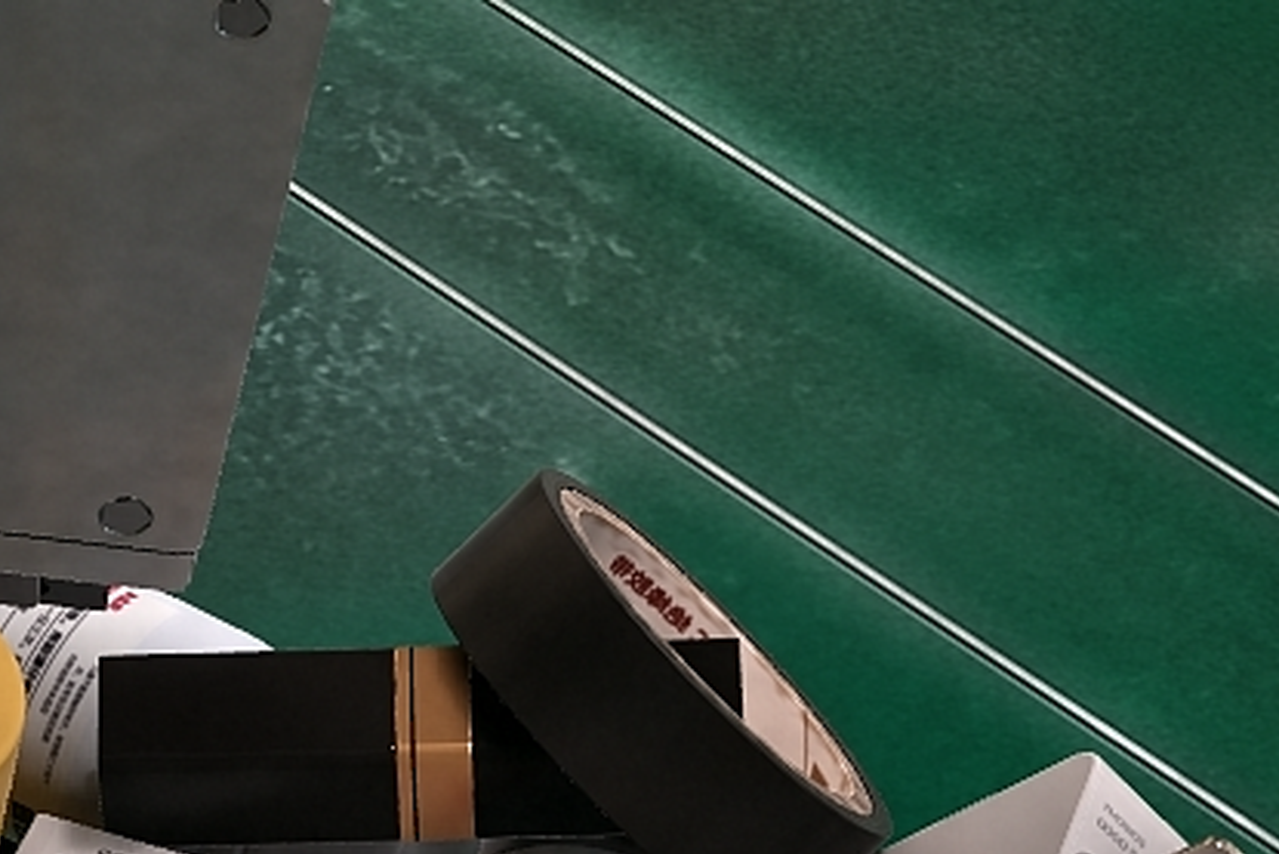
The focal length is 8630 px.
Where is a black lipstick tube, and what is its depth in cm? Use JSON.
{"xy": [214, 722], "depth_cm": 99.6}
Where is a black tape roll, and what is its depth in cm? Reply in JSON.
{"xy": [682, 796], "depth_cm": 98.4}
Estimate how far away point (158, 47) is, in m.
0.82
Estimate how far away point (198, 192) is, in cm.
83.8
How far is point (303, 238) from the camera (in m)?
1.12
